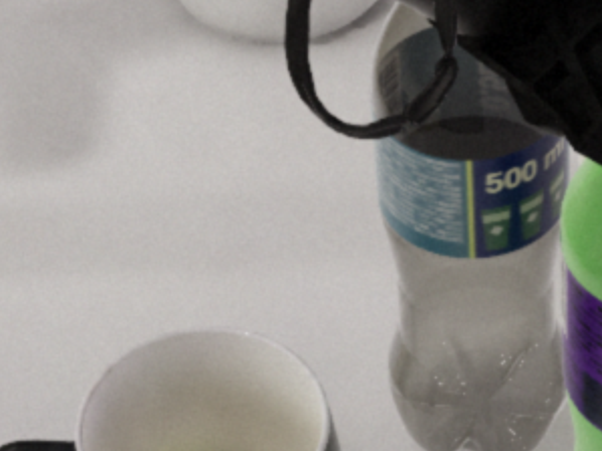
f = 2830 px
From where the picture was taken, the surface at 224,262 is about 106.5 centimeters away.
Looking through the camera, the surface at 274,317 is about 104.5 centimeters away.
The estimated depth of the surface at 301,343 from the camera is 103.5 centimeters.
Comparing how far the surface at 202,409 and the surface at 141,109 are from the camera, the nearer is the surface at 202,409.
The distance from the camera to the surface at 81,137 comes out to 111.5 centimeters.
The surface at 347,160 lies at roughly 109.7 centimeters from the camera.
